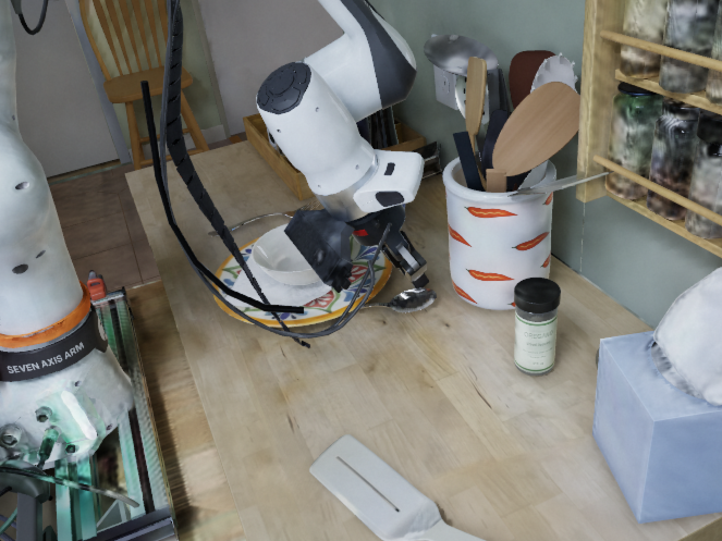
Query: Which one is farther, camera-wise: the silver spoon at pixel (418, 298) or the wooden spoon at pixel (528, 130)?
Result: the silver spoon
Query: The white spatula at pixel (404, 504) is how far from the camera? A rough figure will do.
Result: 67 centimetres
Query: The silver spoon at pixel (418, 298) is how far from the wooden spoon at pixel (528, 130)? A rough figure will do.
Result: 28 centimetres
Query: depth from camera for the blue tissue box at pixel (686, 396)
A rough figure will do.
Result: 57 centimetres
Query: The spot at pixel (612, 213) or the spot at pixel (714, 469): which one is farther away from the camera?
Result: the spot at pixel (612, 213)
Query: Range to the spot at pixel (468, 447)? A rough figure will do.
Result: 72 centimetres
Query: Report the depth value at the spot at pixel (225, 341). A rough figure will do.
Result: 93 centimetres
